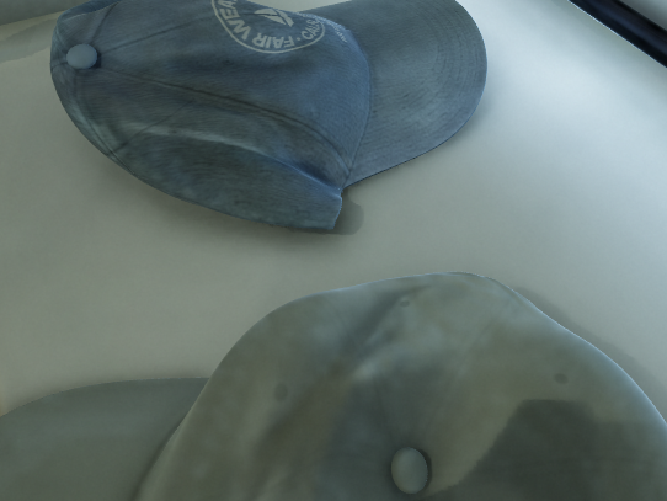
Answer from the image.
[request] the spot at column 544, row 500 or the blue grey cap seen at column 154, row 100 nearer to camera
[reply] spot at column 544, row 500
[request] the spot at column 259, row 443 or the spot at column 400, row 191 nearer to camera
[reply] spot at column 259, row 443
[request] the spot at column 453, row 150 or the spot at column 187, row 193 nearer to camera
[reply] spot at column 187, row 193
